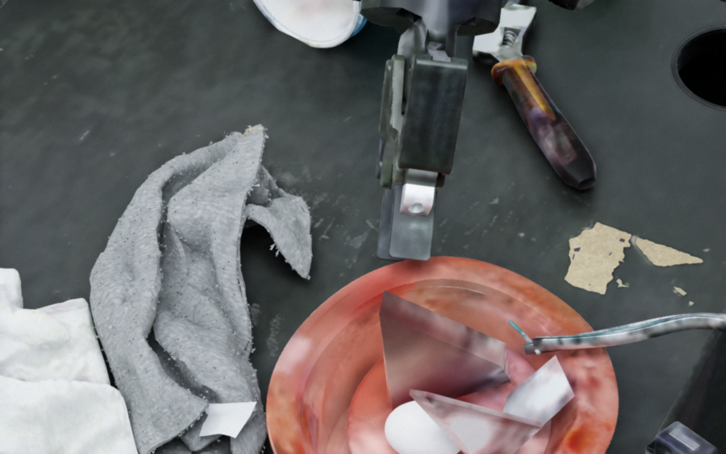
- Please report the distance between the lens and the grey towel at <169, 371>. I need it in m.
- ~1.20 m.
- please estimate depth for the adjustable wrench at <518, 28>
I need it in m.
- ~1.40 m.
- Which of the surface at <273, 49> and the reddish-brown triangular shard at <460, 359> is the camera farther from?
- The surface at <273, 49>.
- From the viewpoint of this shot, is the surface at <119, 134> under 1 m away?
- Nope.
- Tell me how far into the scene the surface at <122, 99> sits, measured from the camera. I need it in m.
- ~1.38 m.
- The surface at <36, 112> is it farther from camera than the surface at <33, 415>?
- Yep.
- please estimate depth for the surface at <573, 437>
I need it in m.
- ~1.13 m.
